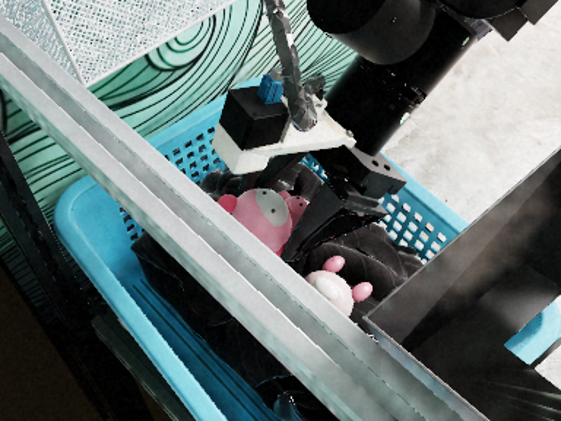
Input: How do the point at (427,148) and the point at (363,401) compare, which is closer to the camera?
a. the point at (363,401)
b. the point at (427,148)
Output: a.
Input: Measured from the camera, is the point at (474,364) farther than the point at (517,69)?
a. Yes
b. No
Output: b.
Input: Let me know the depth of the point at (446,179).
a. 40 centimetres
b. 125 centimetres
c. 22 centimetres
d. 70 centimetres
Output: d.
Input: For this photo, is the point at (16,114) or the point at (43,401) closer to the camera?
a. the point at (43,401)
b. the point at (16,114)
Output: b.
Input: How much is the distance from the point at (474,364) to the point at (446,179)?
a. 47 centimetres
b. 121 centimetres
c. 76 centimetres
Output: a.
